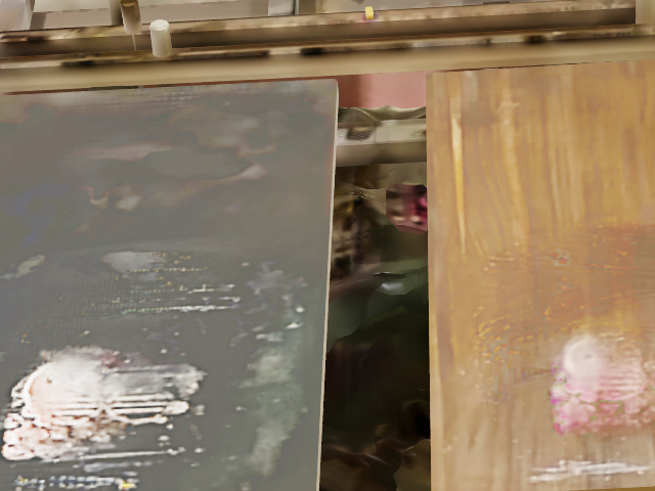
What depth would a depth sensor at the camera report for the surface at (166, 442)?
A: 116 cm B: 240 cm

B

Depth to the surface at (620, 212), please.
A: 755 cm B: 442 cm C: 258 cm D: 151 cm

C

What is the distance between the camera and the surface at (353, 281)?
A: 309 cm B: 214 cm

A

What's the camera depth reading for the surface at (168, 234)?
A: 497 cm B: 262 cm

B

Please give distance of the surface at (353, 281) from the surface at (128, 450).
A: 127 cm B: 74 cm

B

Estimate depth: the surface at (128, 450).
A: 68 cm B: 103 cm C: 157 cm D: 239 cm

D

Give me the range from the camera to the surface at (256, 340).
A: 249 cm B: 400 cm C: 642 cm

A

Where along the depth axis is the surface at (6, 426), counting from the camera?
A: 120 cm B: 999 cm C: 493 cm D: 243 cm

D

